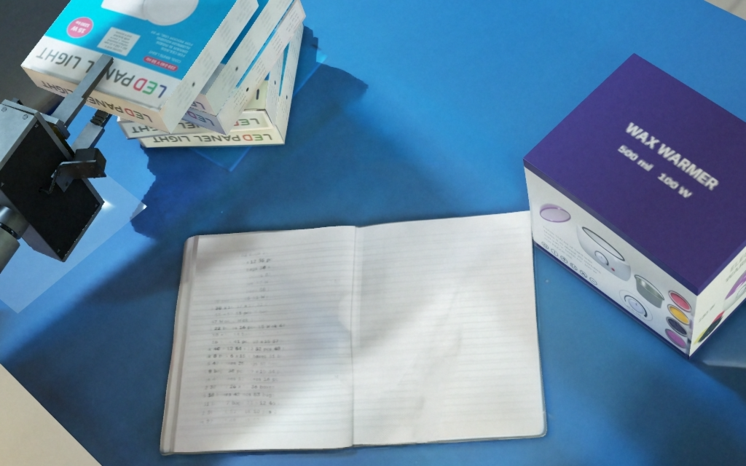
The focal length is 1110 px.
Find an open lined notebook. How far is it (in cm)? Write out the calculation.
Location: (368, 349)
Edges: (172, 351), (536, 323)
Span in pixels = √((536 − 172)² + (351 − 323)²) = 365 px
Physical span ≈ 37.9 cm
Depth = focal length × physical span / span in pixels = 1110 × 37.9 / 365 = 115.3 cm
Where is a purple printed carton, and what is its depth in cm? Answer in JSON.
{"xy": [650, 181], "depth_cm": 97.5}
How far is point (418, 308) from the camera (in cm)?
113.4
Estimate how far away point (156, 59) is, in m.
1.108
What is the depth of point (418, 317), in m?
1.129
